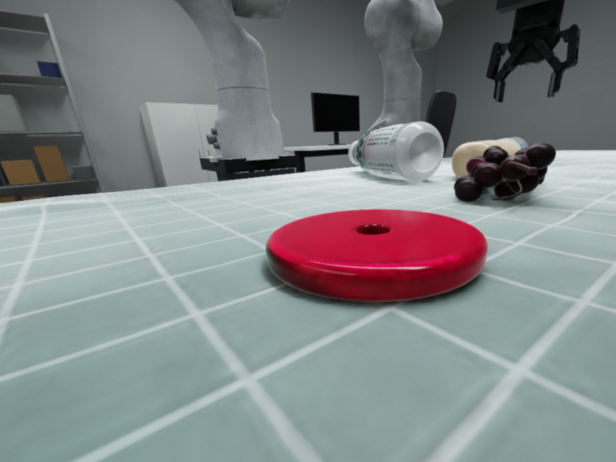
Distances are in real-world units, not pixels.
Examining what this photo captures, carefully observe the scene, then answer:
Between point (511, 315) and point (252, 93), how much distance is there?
2.291ft

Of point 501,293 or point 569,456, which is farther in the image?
point 501,293

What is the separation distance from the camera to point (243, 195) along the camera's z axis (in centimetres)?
35.0

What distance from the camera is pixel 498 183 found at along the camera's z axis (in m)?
0.24

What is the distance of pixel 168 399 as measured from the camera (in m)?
0.07

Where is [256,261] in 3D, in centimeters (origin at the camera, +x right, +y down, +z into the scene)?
(-2.2, 1.6, 14.3)

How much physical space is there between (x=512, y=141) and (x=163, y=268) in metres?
0.45

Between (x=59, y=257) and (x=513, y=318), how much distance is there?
0.679 feet

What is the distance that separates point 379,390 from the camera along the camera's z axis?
0.195 feet

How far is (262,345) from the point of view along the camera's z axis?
8.0 cm

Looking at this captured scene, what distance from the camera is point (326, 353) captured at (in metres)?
0.07

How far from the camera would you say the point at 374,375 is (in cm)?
6.4

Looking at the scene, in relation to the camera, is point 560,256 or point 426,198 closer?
point 560,256

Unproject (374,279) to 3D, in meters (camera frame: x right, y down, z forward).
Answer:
(0.021, 0.016, 0.093)

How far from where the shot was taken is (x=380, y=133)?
0.41 metres

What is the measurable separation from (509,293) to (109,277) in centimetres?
15.6
